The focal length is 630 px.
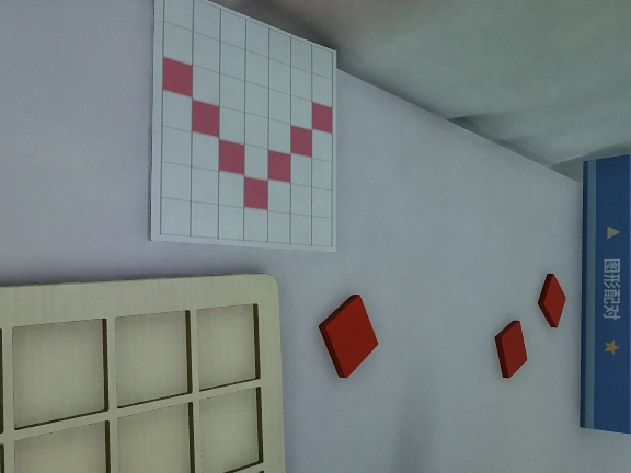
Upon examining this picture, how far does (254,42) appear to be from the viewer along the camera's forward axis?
0.239 meters

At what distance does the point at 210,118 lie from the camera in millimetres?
221

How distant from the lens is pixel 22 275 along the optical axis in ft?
0.567

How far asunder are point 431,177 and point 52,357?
0.213 metres

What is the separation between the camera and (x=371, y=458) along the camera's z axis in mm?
279

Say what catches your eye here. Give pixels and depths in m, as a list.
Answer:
- red square tile (511, 339): 0.370 m
- blue game box (626, 243): 0.448 m
- white pattern card (254, 158): 0.236 m

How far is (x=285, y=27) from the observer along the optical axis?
28.8 cm

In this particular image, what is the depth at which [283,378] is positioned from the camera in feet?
0.796

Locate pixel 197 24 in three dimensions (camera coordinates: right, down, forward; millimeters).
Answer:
(-41, -74, 220)

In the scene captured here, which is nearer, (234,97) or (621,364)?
(234,97)

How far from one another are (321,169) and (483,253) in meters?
0.142

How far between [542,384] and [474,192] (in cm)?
14.1

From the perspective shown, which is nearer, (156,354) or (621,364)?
(156,354)

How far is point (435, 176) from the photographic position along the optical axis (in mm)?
330

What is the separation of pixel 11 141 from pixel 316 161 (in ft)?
0.399

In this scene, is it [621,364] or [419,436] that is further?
[621,364]

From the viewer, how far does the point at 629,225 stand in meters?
0.449

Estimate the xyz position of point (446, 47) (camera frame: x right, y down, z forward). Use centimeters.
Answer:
(5.7, -8.2, 27.6)
